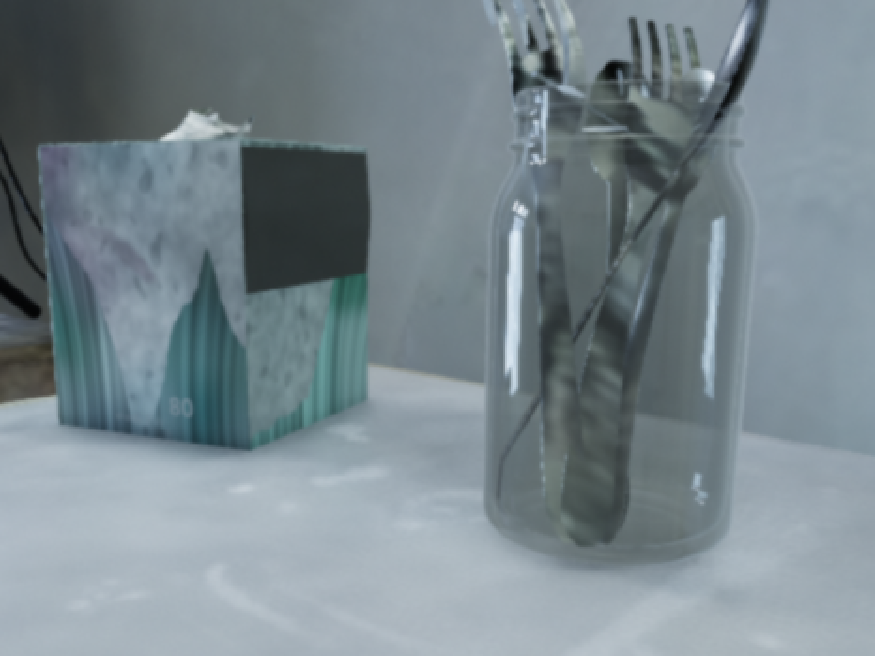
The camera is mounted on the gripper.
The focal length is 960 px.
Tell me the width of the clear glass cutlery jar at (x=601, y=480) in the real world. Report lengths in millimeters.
Close to 75 mm.

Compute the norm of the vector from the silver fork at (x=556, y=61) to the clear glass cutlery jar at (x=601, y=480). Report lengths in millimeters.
They're about 135 mm apart.

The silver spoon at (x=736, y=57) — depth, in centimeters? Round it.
Somewhere near 28 cm.

